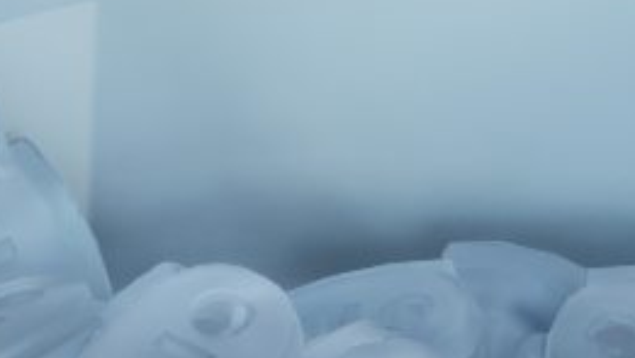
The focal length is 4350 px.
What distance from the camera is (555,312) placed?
0.402 metres

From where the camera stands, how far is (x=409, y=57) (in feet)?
1.357

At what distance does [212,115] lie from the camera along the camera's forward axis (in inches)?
16.25

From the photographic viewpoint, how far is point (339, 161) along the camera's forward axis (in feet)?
1.374

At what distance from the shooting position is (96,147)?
40.9 centimetres

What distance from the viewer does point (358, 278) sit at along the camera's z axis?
1.317 feet

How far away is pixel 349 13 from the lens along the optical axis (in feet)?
1.346

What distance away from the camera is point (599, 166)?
1.372ft
